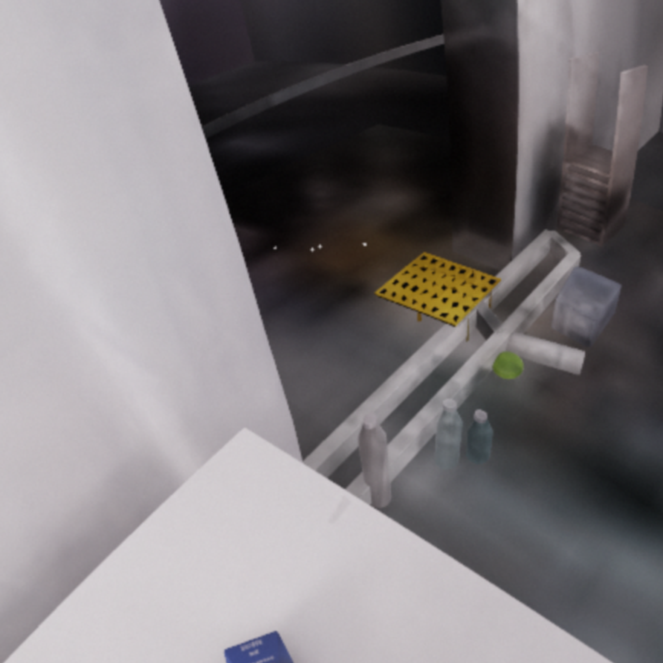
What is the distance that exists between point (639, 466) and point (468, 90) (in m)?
1.18

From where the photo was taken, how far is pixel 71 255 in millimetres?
441

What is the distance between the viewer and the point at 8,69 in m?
0.34

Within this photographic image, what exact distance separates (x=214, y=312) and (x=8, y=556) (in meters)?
0.34

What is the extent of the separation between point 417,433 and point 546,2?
1.35 meters

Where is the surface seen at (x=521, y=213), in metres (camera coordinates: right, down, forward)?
(0.622, -0.422, 1.813)

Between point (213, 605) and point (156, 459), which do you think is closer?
point (213, 605)

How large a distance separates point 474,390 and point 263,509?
1.13 meters

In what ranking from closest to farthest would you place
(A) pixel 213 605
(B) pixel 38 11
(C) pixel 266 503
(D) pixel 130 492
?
(B) pixel 38 11
(A) pixel 213 605
(C) pixel 266 503
(D) pixel 130 492

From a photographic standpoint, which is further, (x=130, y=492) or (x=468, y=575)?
(x=130, y=492)

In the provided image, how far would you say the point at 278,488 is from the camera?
50.2 cm

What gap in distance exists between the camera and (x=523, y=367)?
60.00 inches

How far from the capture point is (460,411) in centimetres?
146.2

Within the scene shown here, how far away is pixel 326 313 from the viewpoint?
1.86 meters

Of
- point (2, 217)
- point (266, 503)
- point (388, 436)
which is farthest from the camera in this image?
point (388, 436)

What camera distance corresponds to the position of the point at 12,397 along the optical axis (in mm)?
443

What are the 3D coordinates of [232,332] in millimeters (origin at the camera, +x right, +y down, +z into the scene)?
(-110, -1, 634)

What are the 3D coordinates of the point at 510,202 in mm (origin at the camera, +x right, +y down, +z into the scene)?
(567, -440, 1754)

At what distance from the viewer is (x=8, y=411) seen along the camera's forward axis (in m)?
0.44

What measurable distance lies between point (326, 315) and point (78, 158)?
4.756 feet

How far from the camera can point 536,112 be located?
1.65 m

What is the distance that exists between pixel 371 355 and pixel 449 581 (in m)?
1.27

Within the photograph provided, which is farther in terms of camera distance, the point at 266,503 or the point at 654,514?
the point at 654,514
